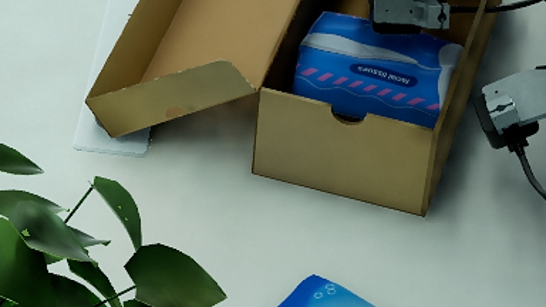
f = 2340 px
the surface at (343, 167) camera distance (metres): 1.87
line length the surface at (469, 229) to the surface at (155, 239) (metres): 0.25
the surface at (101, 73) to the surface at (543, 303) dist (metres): 0.41
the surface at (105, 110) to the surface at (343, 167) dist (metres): 0.20
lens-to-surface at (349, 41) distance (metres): 1.98
